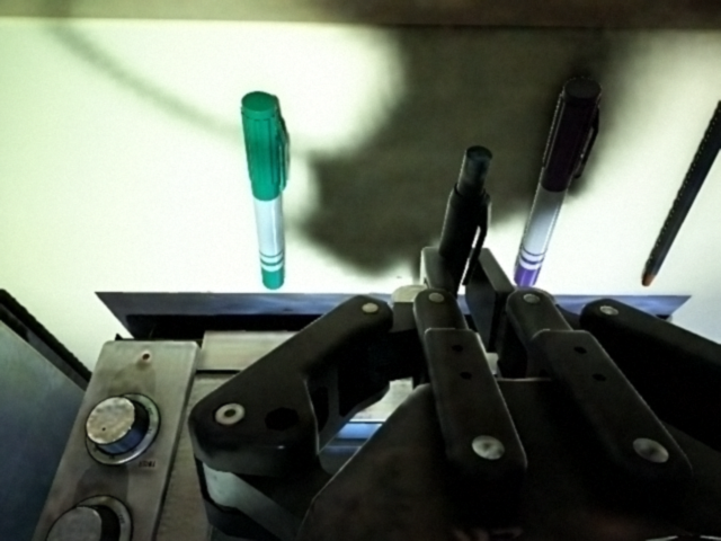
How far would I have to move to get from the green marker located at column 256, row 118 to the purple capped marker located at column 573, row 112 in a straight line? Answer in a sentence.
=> It's about 13.3 cm.
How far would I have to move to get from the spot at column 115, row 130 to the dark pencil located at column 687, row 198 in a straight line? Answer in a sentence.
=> It's about 29.1 cm.
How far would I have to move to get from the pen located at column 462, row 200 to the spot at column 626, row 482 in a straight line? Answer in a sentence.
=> It's about 8.3 cm.
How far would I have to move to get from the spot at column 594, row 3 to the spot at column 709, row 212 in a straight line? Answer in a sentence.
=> It's about 14.8 cm.
